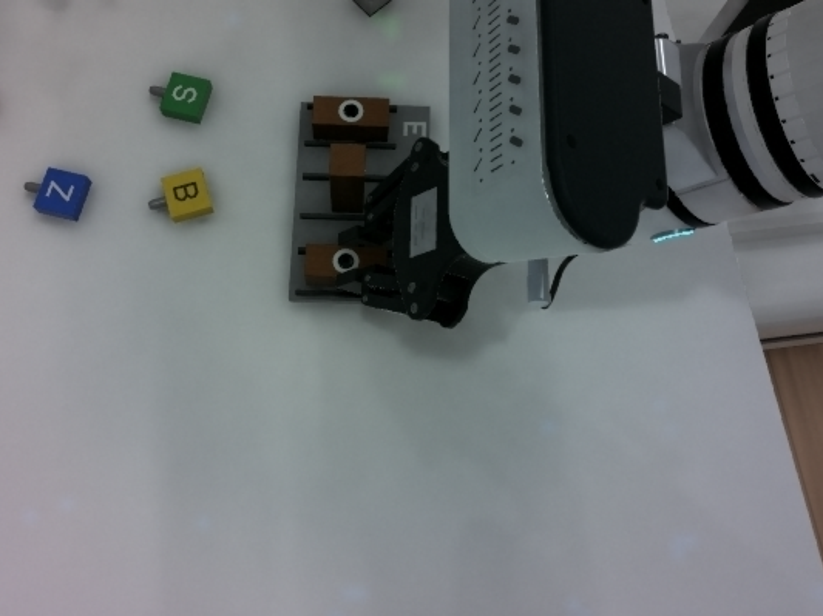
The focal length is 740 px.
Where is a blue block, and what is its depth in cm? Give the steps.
Pixel: (74, 187)
Edge pixels: (25, 184), (86, 200)
Apparent span = sqrt((86 - 25)^2 + (200 - 184)^2) = 63 px
Physical span: about 3.6 cm
Distance = focal length * physical span / apparent span = 740 * 3.6 / 63 = 42.3 cm
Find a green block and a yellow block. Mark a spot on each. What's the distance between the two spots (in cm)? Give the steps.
Green block: pixel (187, 101), depth: about 44.1 cm
Yellow block: pixel (193, 203), depth: about 42.3 cm
Offset across the image: about 6.4 cm
Depth offset = 44.1 - 42.3 = 1.8 cm
Total distance = sqrt(offset across the image^2 + depth offset^2) = sqrt(6.4^2 + 1.8^2) = 6.6 cm
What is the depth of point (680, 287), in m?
0.420
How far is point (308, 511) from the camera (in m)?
0.386
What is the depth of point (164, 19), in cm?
46.8
